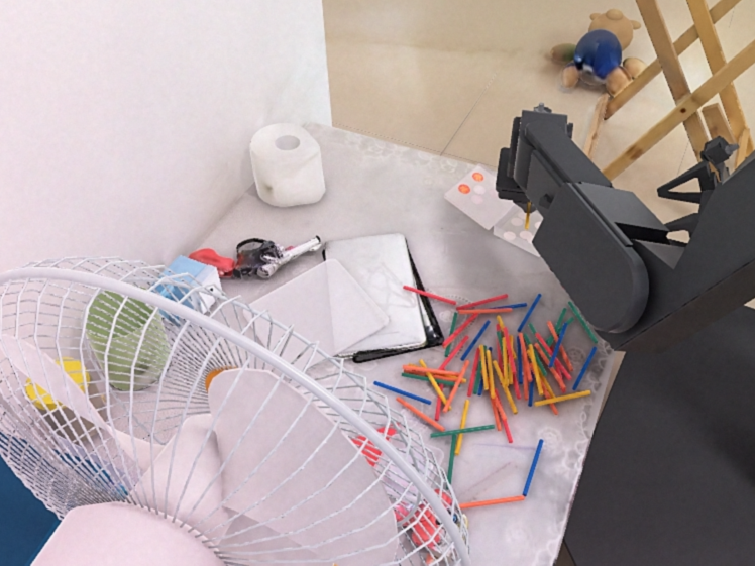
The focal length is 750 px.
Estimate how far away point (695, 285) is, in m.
0.62
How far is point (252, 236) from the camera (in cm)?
109.6
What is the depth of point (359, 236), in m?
1.10
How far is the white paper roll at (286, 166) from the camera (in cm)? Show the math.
Physical size: about 12.7 cm
Edge pixels: (281, 123), (292, 205)
Size in pixels = sqrt((292 - 281)^2 + (205 - 123)^2) = 83 px
Distance from the camera = focal length * physical size / size in pixels = 750 * 12.7 / 83 = 114.8 cm
